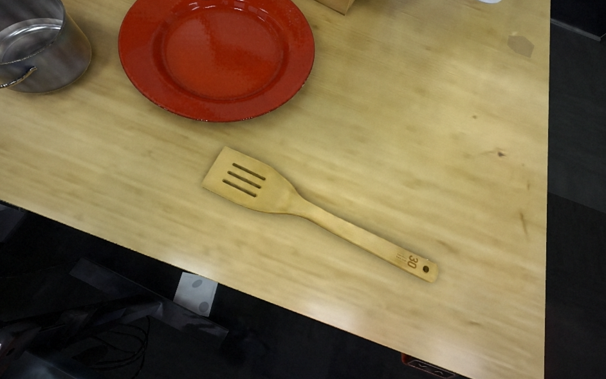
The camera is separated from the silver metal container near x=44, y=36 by 321 mm.
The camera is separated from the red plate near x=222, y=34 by 360 mm.
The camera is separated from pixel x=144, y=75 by 305 mm.
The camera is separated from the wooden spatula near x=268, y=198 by 293 mm.
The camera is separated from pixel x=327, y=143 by 335 mm.
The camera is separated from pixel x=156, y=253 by 268 mm.
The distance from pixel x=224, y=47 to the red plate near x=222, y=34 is 26 mm.
